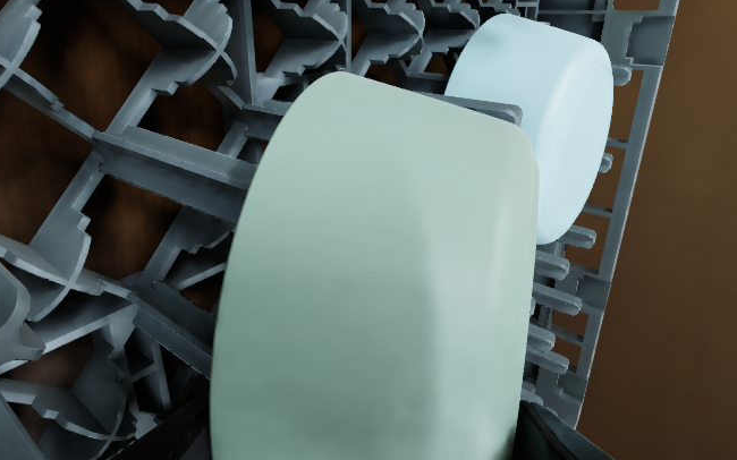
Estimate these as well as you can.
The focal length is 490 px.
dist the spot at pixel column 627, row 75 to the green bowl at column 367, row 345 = 272 mm
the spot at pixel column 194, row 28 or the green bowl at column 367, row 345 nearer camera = the green bowl at column 367, row 345
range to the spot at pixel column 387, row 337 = 78 mm
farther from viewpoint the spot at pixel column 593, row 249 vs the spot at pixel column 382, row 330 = the spot at pixel column 593, row 249
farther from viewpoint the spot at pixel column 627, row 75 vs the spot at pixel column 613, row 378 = the spot at pixel column 613, row 378
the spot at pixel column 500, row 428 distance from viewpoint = 81 mm
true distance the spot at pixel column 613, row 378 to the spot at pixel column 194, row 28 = 499 mm
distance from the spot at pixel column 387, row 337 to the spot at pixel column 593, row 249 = 435 mm
